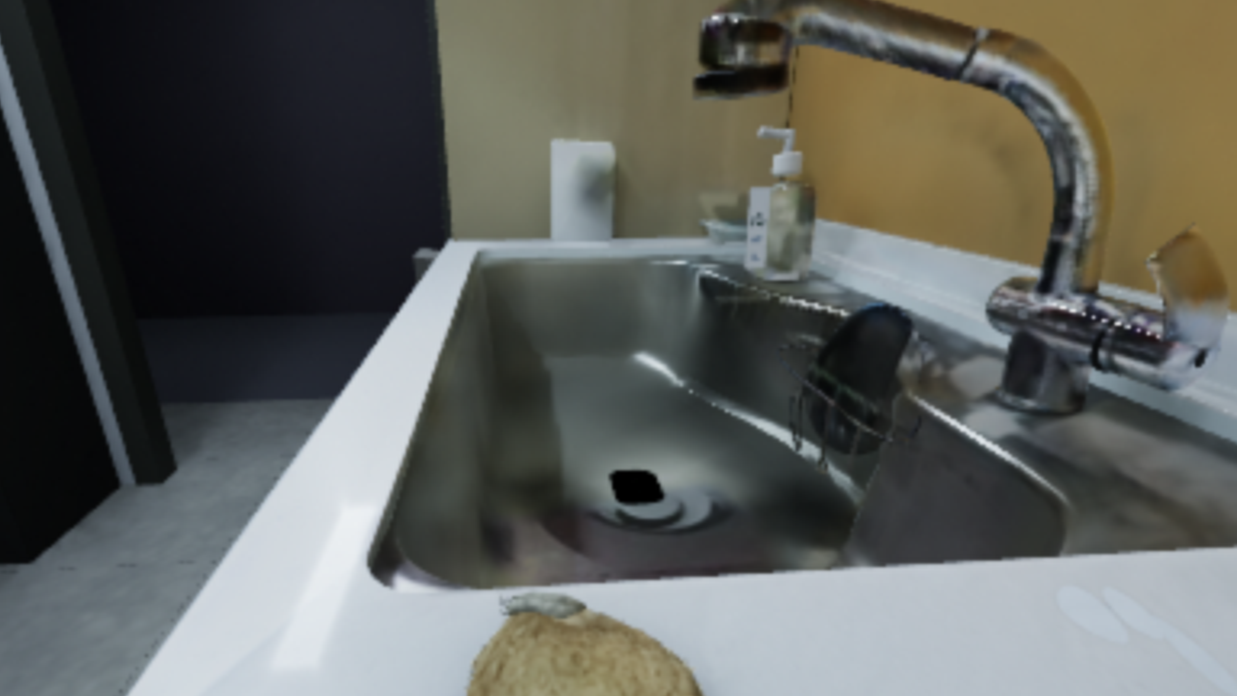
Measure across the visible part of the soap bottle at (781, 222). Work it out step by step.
Real size ≈ 12.6 cm
Edges: (778, 279), (784, 183)
Size in the image = sqrt((784 - 778)^2 + (279 - 183)^2) = 96 px
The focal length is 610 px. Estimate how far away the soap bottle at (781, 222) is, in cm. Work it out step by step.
Depth = focal length * real size / size in the image = 610 * 12.6 / 96 = 80.1 cm
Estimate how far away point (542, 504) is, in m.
0.675
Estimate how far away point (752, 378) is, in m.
0.854
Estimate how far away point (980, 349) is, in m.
0.557
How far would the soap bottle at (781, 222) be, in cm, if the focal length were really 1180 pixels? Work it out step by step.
Depth = focal length * real size / size in the image = 1180 * 12.6 / 96 = 154.9 cm
